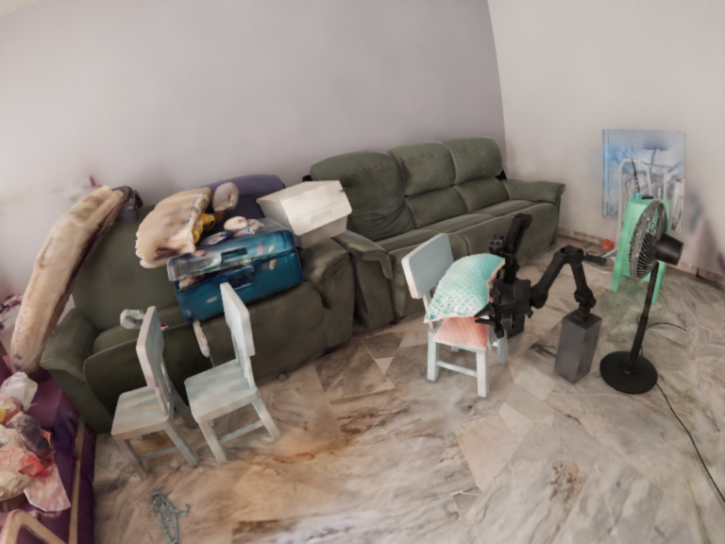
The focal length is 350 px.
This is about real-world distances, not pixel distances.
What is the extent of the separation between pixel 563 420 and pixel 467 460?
0.464 m

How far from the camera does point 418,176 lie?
262.5 centimetres

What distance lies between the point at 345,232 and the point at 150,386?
4.595ft

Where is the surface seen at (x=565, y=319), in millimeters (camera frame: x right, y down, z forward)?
(919, 215, 1409)

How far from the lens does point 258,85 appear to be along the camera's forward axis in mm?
2207

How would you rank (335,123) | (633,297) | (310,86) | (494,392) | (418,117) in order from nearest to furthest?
(494,392)
(633,297)
(310,86)
(335,123)
(418,117)

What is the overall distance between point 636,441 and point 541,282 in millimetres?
819

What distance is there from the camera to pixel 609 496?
0.864 m

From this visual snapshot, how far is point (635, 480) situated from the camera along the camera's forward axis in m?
0.874

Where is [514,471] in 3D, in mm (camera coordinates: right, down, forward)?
(571, 748, 1095)

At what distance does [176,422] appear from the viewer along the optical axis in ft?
5.108

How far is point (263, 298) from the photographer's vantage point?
1715 millimetres

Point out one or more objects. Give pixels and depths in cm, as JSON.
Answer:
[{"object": "storage bin", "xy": [321, 201], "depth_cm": 188.4}, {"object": "chair", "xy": [140, 420], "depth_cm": 118.0}, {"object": "fan", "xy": [615, 374], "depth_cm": 136.8}, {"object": "turquoise pillow", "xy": [470, 285], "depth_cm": 129.1}]

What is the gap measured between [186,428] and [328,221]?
4.367 feet

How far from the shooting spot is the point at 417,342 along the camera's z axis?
199.3cm

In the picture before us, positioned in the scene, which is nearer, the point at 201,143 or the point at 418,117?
the point at 201,143

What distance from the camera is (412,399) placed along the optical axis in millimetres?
1576

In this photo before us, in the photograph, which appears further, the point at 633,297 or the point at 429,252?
the point at 633,297
